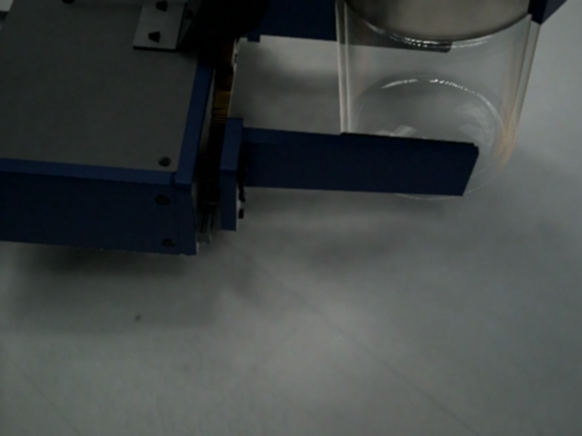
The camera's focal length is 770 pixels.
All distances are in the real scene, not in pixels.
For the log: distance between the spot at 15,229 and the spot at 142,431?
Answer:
8.7 centimetres
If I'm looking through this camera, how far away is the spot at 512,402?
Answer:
26.7 centimetres
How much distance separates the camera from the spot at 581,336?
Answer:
27.9 centimetres
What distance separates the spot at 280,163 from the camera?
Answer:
28.9 centimetres
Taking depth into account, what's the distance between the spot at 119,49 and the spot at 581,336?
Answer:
20.2 centimetres
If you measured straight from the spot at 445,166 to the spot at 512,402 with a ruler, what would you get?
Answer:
8.9 centimetres
